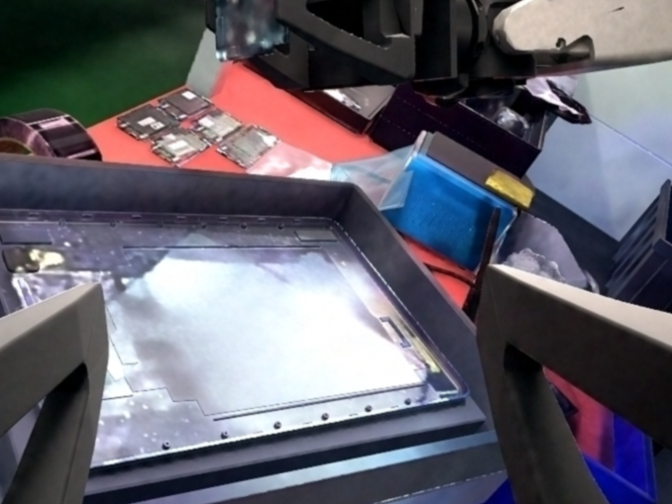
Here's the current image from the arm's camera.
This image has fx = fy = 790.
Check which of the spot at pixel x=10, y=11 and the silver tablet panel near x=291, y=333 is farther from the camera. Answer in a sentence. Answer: Between the silver tablet panel near x=291, y=333 and the spot at pixel x=10, y=11, the one that lies farther from the camera is the spot at pixel x=10, y=11.
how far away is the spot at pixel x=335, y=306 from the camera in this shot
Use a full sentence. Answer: The distance between the camera and the spot at pixel x=335, y=306 comes out to 47.1 centimeters.
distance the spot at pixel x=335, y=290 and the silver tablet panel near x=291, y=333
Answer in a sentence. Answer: The estimated distance from the silver tablet panel near x=291, y=333 to the spot at pixel x=335, y=290 is 6.2 centimeters.
